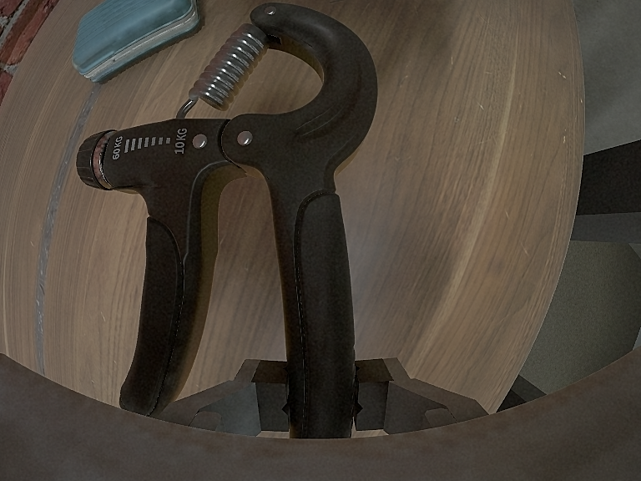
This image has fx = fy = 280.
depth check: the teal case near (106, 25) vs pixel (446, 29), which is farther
pixel (446, 29)
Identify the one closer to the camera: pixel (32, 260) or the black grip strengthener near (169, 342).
black grip strengthener near (169, 342)
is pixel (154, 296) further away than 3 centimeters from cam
Yes
